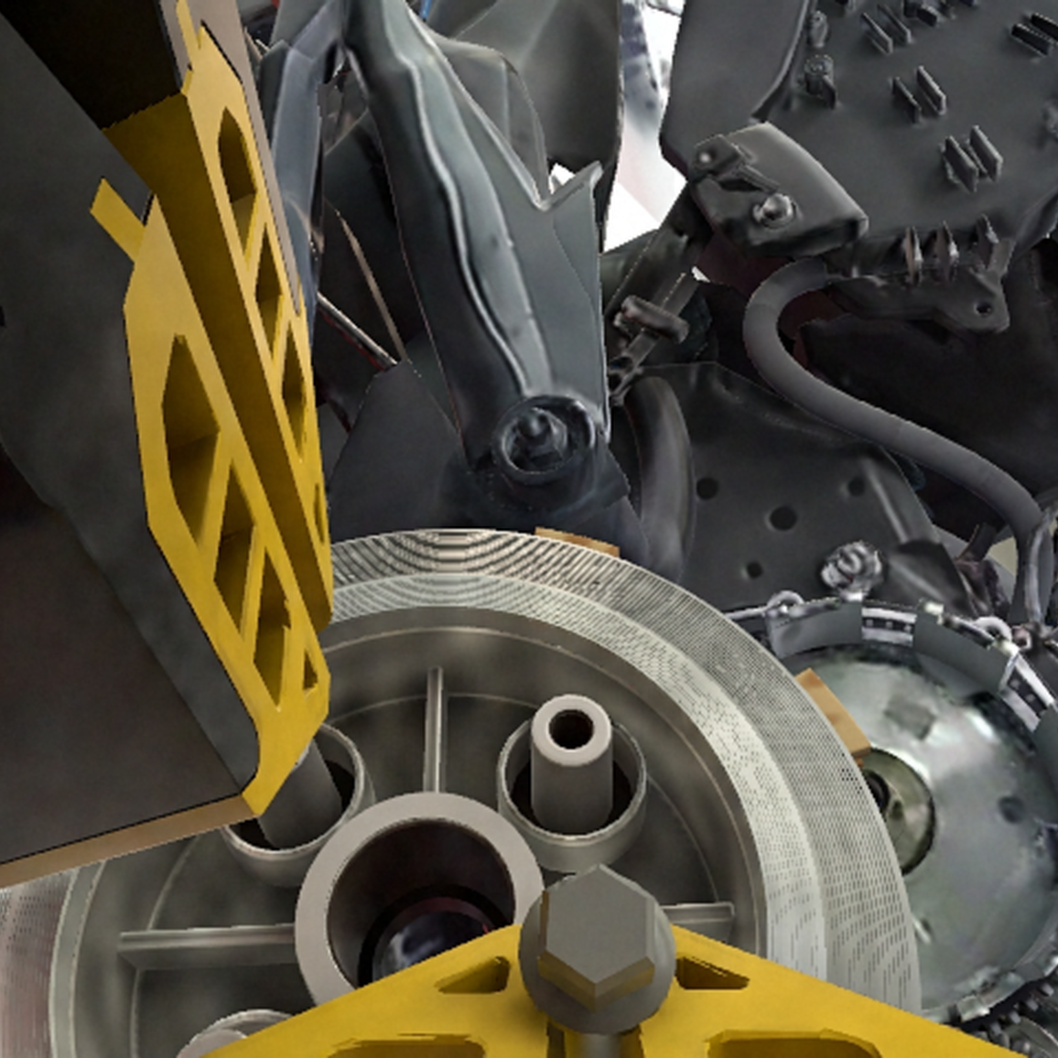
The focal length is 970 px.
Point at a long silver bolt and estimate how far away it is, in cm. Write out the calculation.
Location: (569, 951)
Opposite edges: (552, 886), (639, 1022)
Apparent span = √((639 − 552)² + (1022 − 886)²) = 161 px
Actual span ≈ 1.1 cm
Distance from the camera = focal length × actual span / apparent span = 970 × 1.1 / 161 = 6.6 cm
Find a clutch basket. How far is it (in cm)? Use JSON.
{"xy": [1012, 768], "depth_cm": 29.5}
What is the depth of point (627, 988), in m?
0.066
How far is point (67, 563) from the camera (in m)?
0.044
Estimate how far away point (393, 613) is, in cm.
13.2
